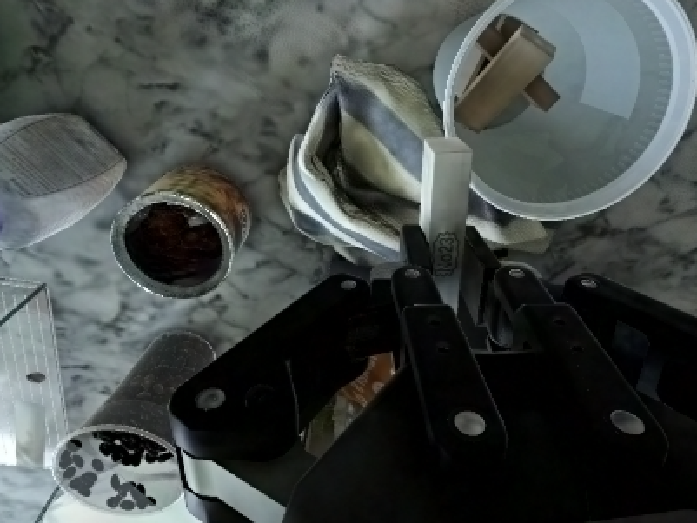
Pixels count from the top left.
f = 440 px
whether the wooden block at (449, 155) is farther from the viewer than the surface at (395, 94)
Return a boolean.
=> False
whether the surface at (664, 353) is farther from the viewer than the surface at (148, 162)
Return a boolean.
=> False
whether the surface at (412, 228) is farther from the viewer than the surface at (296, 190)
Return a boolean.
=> False
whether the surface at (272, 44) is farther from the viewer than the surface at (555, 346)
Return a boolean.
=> True
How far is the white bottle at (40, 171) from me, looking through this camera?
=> 0.273 metres.
